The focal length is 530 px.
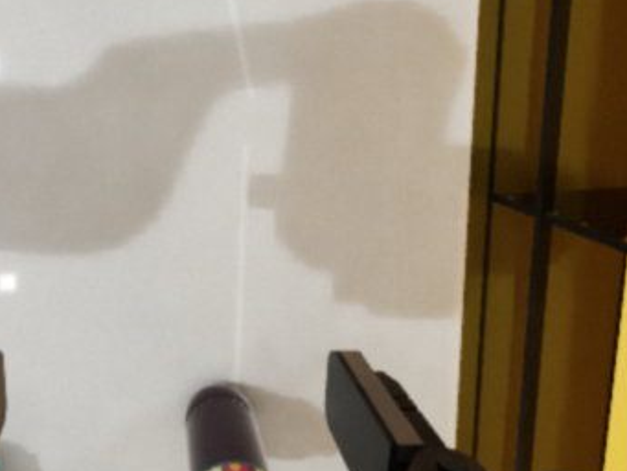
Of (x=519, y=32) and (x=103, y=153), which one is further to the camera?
(x=519, y=32)

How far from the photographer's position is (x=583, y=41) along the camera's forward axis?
0.49 meters

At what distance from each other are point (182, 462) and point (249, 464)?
0.467 ft

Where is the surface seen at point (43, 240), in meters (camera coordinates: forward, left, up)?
(0.414, 0.228, -0.007)

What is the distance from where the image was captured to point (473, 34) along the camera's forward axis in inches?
18.26

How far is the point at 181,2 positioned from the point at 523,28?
275mm

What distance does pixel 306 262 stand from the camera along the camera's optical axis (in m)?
0.48

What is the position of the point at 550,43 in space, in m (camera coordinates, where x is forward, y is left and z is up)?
(0.418, -0.157, 0.136)

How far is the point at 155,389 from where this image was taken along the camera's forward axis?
1.585 ft

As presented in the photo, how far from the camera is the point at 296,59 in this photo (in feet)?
1.41

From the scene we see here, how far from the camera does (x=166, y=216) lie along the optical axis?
43.8 cm

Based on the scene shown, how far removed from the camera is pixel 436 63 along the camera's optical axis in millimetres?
463

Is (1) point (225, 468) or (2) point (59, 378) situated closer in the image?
(1) point (225, 468)

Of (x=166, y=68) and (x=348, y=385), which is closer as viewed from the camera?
(x=348, y=385)

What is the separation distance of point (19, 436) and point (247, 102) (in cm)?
37.0

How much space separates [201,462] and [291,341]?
0.447 feet

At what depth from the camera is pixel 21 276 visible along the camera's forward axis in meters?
0.42
